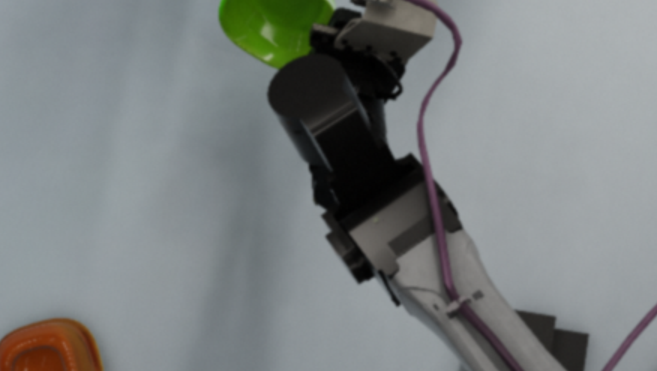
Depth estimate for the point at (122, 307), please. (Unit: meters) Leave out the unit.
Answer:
1.31
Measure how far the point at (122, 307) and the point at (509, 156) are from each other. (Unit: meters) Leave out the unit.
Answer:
0.39
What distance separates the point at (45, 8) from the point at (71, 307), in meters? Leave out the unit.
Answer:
0.28
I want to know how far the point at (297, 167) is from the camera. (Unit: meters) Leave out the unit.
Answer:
1.33
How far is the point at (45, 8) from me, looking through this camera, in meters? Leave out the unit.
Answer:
1.35
